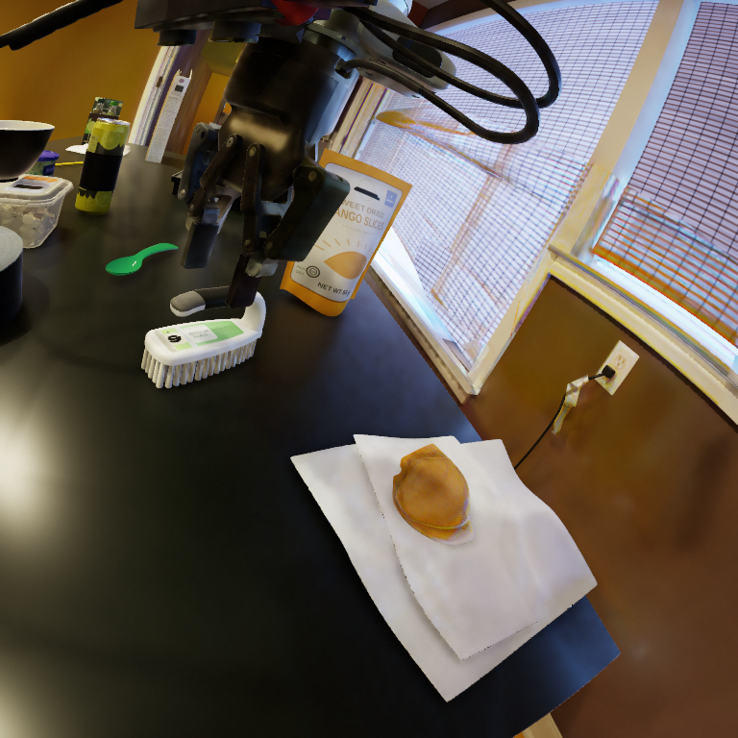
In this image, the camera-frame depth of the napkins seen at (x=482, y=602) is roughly 201 mm.
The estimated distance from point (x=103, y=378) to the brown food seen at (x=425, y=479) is 243 mm.
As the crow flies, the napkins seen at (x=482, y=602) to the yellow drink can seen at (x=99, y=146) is 665 mm.
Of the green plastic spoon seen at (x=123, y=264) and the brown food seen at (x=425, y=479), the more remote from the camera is the green plastic spoon.
